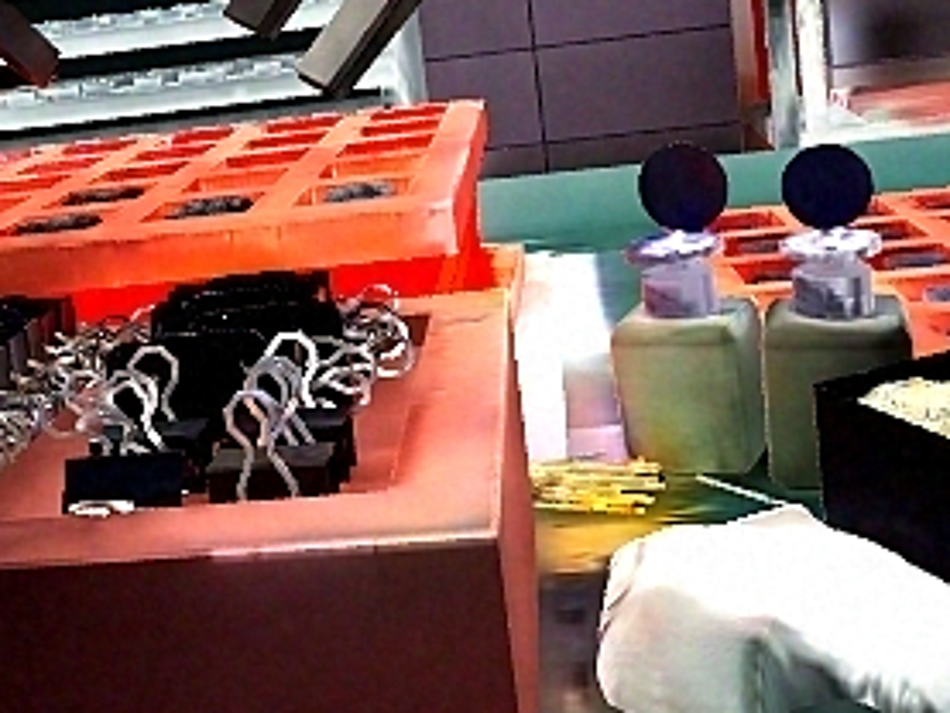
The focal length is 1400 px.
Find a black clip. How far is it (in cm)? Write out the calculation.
Position in the image: (94, 485)
Opposite edges: (66, 462), (191, 462)
Span in the image = 191 - 66 = 125 px
Physical span: about 3.3 cm
Distance from the camera = focal length * physical span / span in the image = 1400 * 3.3 / 125 = 37.0 cm
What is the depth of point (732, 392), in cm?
55.5
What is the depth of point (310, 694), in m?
0.329
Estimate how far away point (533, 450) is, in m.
0.621
